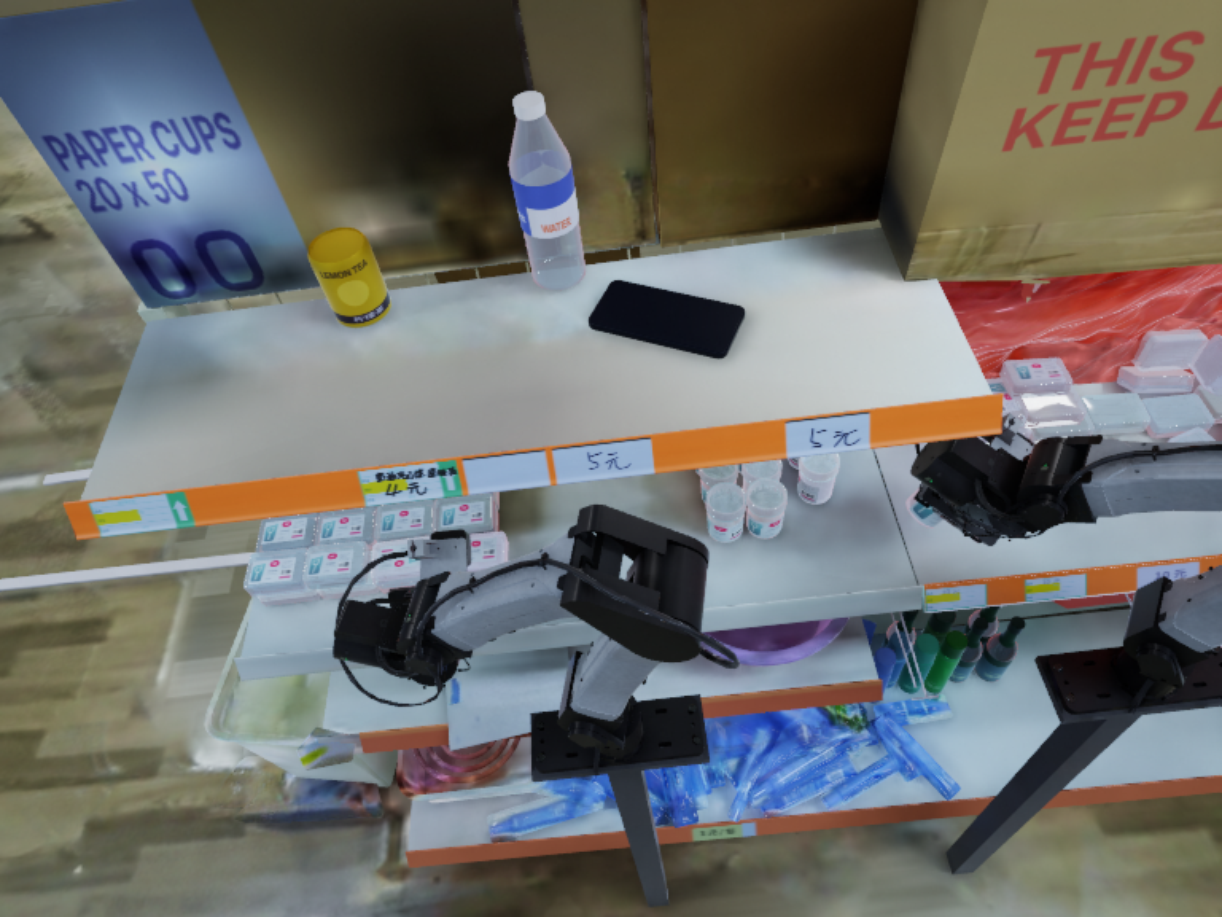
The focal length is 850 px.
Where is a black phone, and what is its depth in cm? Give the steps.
Location: (656, 316)
Opposite edges: (598, 301), (736, 334)
Apparent size = sqrt((736 - 598)^2 + (334 - 301)^2) = 142 px
Real size ≈ 15.7 cm
Distance from the camera = focal length * real size / apparent size = 850 * 15.7 / 142 = 94.0 cm
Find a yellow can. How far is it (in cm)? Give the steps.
Location: (341, 271)
Opposite edges: (329, 231), (372, 324)
Apparent size = sqrt((372 - 329)^2 + (324 - 231)^2) = 102 px
Real size ≈ 10.9 cm
Distance from the camera = focal length * real size / apparent size = 850 * 10.9 / 102 = 90.8 cm
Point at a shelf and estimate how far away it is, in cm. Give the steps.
Location: (341, 401)
Opposite edges: (108, 426), (960, 328)
Apparent size = sqrt((960 - 108)^2 + (426 - 328)^2) = 858 px
Real size ≈ 89.8 cm
Distance from the camera = focal length * real size / apparent size = 850 * 89.8 / 858 = 89.0 cm
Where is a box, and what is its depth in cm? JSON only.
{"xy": [1184, 343], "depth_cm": 119.8}
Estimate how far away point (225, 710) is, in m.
1.691
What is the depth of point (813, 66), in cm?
82.9
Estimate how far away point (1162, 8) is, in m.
0.677
